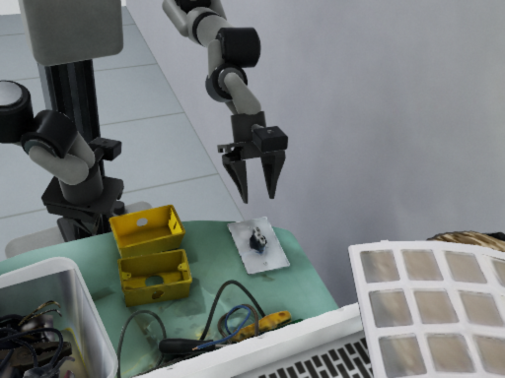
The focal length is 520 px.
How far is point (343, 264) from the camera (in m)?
1.38
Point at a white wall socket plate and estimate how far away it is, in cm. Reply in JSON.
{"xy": [257, 244], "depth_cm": 90.2}
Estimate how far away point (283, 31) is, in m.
1.42
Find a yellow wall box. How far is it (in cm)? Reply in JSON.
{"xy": [160, 231], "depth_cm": 91.5}
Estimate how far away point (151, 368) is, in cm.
72.7
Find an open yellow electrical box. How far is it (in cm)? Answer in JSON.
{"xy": [175, 288], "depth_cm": 80.0}
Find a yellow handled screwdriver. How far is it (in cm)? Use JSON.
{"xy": [266, 321], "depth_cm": 78.5}
